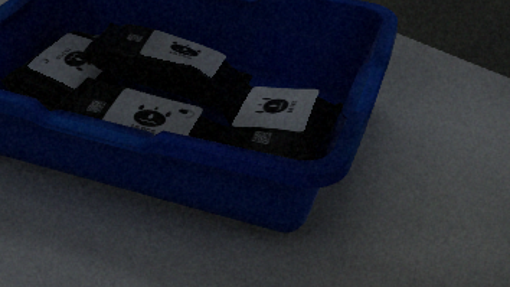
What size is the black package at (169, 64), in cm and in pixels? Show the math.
True size ≈ 12.9 cm
Endpoints: (93, 39), (240, 89)
Size in pixels = √((240 − 93)² + (89 − 39)²) = 155 px
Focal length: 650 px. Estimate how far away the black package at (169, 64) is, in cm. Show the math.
Distance from the camera = focal length × true size ÷ size in pixels = 650 × 12.9 ÷ 155 = 54.1 cm
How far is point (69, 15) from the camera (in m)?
0.614
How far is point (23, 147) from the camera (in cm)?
47.3
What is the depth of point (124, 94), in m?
0.496
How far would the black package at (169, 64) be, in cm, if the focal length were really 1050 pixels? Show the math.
Distance from the camera = focal length × true size ÷ size in pixels = 1050 × 12.9 ÷ 155 = 87.4 cm
